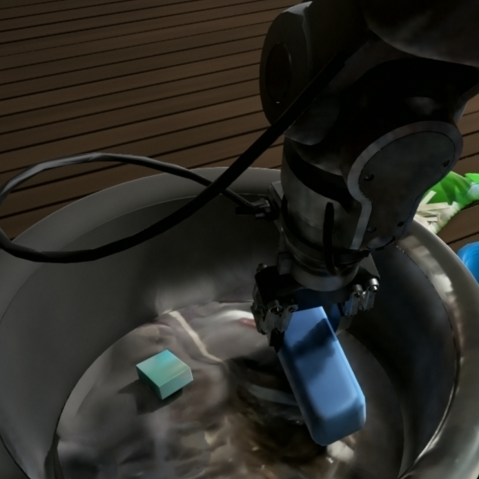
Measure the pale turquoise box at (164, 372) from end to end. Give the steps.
True size: about 3.8 cm
Endpoints: (146, 384), (182, 361)
Apparent size = sqrt((182 - 146)^2 + (384 - 361)^2) = 43 px
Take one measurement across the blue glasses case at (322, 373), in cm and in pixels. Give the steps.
True size: about 5.4 cm
Endpoints: (291, 387), (348, 363)
Apparent size = sqrt((348 - 291)^2 + (387 - 363)^2) = 62 px
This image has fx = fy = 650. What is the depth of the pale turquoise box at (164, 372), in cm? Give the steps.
Depth = focal length * true size / apparent size = 650 * 3.8 / 43 = 57.4 cm
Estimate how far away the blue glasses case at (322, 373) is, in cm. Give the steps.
Depth = focal length * true size / apparent size = 650 * 5.4 / 62 = 56.6 cm
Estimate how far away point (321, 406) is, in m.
0.514
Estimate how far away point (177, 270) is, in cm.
66.8
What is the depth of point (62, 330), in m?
0.590
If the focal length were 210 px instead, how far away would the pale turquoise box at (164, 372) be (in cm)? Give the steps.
Depth = focal length * true size / apparent size = 210 * 3.8 / 43 = 18.6 cm
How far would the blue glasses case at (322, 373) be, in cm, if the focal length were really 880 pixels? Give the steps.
Depth = focal length * true size / apparent size = 880 * 5.4 / 62 = 76.6 cm
